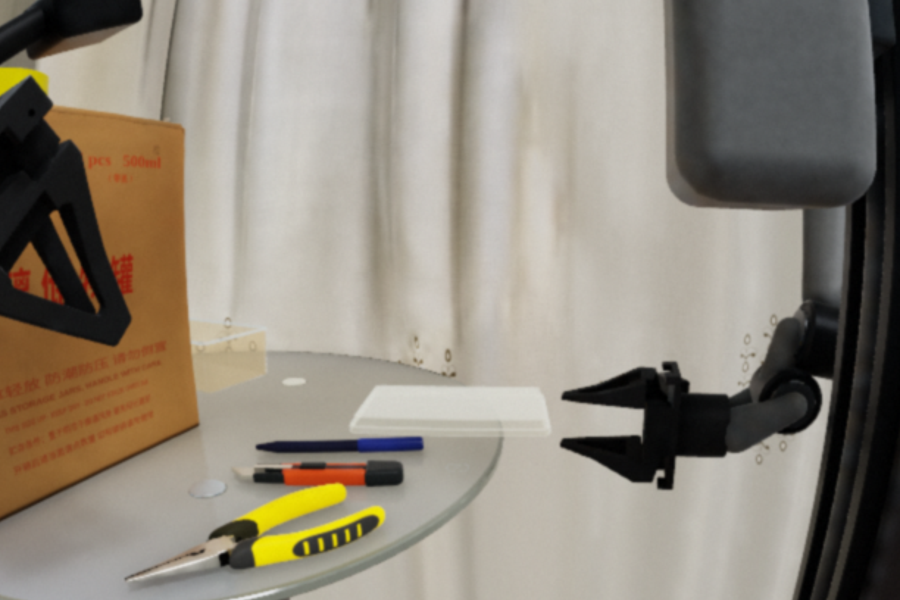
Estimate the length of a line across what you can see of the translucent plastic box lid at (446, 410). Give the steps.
Physical size ≈ 16.7 cm
Opposite edges: (359, 409), (546, 412)
Size in pixels = √((546 − 359)² + (412 − 409)²) = 187 px
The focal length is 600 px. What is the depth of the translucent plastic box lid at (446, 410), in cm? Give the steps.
Distance = focal length × physical size / size in pixels = 600 × 16.7 / 187 = 53.6 cm
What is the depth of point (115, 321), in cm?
19.7
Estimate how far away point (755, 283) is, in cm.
82.3
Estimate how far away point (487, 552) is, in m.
0.710
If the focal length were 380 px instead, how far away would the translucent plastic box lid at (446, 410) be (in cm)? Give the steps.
Distance = focal length × physical size / size in pixels = 380 × 16.7 / 187 = 33.9 cm
